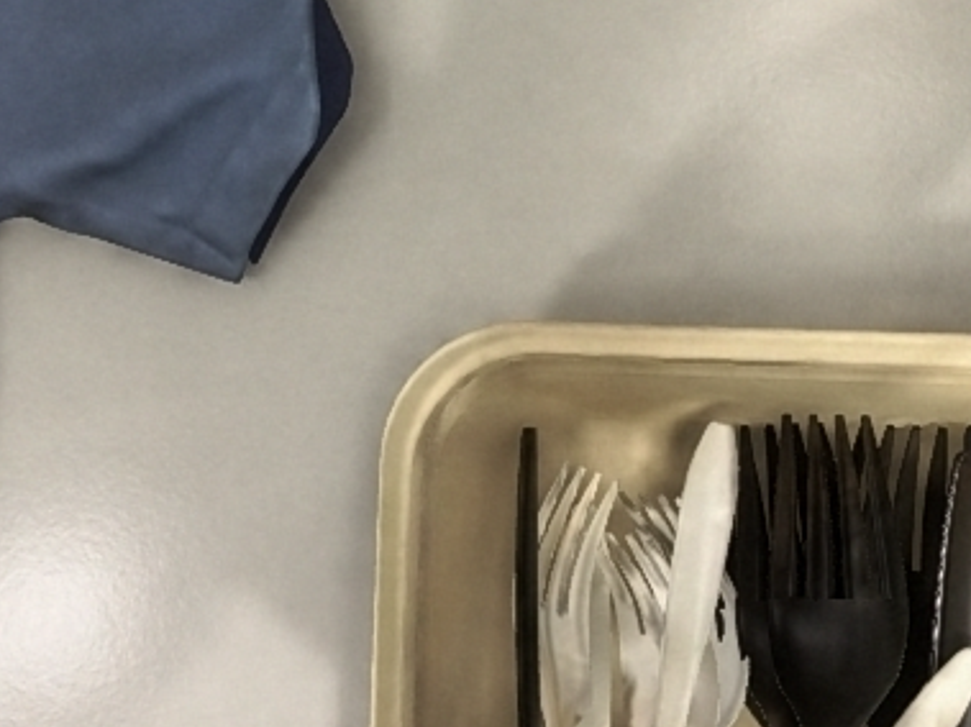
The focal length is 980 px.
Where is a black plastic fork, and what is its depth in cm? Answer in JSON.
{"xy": [841, 687], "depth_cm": 19.8}
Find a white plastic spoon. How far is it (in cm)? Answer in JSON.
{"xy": [695, 615], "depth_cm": 20.0}
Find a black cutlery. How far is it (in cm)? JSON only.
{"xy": [954, 607], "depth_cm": 20.0}
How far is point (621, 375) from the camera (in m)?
0.19
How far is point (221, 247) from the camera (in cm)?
22.3
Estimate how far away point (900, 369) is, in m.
0.18
